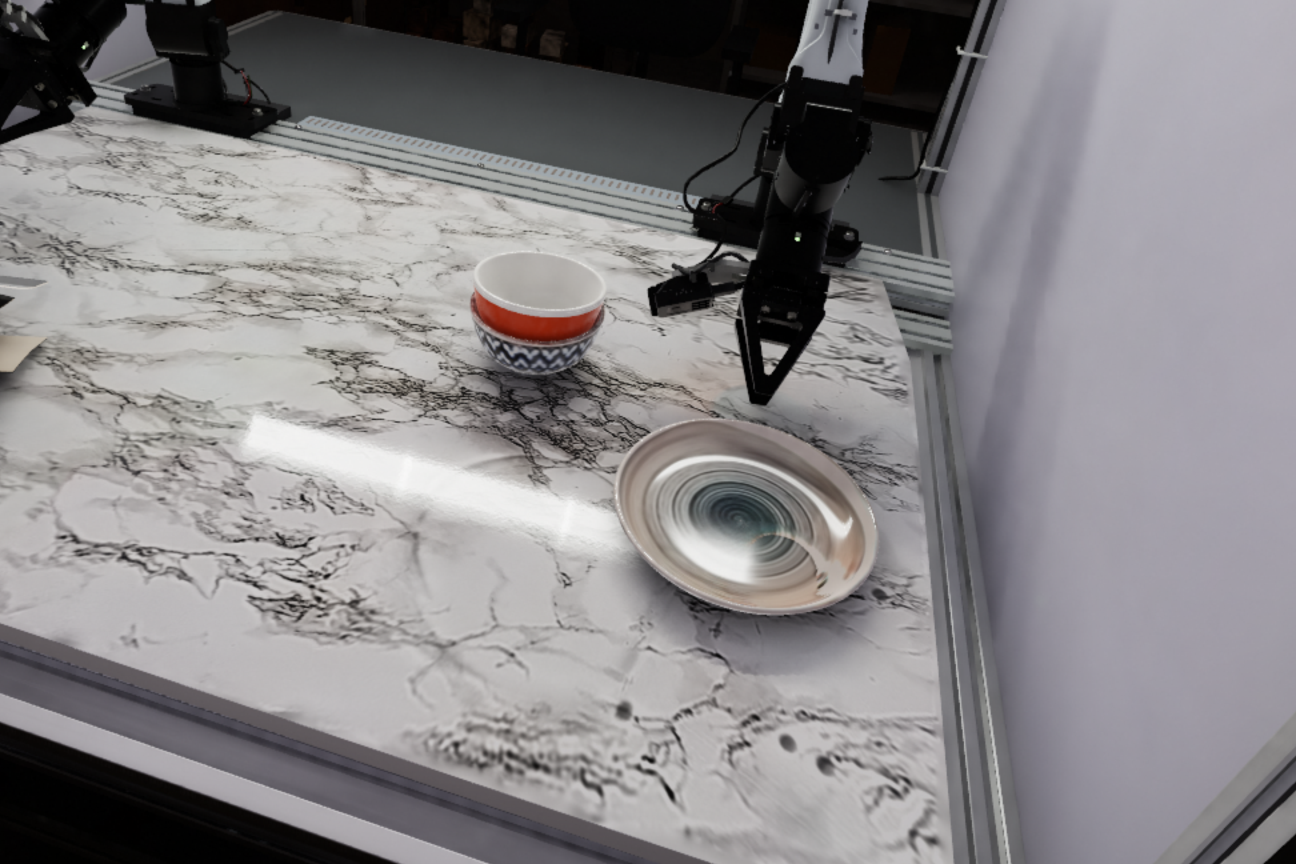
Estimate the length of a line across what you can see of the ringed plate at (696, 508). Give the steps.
Actual size ≈ 19.4 cm
Edge pixels: (616, 473), (875, 560)
Apparent size = √((875 − 616)² + (560 − 473)²) = 273 px
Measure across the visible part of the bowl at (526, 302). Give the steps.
Actual size ≈ 11.1 cm
Edge pixels: (474, 296), (605, 296)
Apparent size = 605 − 474 = 131 px
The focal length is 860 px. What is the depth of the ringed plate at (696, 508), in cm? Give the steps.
Distance from the camera = focal length × actual size ÷ apparent size = 860 × 19.4 ÷ 273 = 61.1 cm
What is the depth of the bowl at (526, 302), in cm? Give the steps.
Distance from the camera = focal length × actual size ÷ apparent size = 860 × 11.1 ÷ 131 = 72.9 cm
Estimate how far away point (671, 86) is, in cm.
152.6
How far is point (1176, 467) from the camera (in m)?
0.436
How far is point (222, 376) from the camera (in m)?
0.726
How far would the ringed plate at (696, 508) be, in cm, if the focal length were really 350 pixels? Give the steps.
Distance from the camera = focal length × actual size ÷ apparent size = 350 × 19.4 ÷ 273 = 24.9 cm
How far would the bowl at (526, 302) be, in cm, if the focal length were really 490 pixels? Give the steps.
Distance from the camera = focal length × actual size ÷ apparent size = 490 × 11.1 ÷ 131 = 41.5 cm
